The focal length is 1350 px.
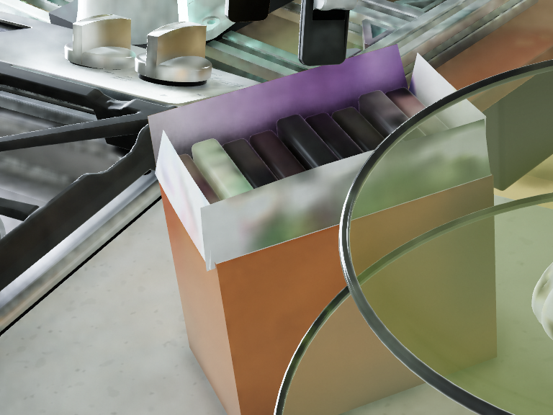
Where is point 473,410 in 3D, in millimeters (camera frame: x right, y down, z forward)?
(49, 51, 339)

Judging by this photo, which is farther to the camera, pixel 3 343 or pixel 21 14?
pixel 21 14

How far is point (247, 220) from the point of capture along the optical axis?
573 mm

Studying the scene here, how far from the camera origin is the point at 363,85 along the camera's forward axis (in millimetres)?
666

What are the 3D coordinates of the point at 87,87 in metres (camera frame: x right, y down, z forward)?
(-0.121, -0.077, 0.866)

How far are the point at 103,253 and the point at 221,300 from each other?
0.209 meters

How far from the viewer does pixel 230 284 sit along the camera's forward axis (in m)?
0.584

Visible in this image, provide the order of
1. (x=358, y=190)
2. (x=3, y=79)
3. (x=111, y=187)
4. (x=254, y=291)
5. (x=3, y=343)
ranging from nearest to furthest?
(x=358, y=190), (x=254, y=291), (x=3, y=343), (x=111, y=187), (x=3, y=79)

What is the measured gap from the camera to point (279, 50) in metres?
1.237

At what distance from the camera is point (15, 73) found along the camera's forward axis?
892mm

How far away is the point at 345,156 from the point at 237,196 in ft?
0.245

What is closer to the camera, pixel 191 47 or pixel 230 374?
pixel 230 374

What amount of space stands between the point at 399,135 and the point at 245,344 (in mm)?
185

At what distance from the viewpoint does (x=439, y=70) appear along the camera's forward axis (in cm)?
124.5

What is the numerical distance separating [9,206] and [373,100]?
23.0 cm

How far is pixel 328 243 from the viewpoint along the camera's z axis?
593 mm

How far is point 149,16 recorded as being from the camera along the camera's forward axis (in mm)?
1246
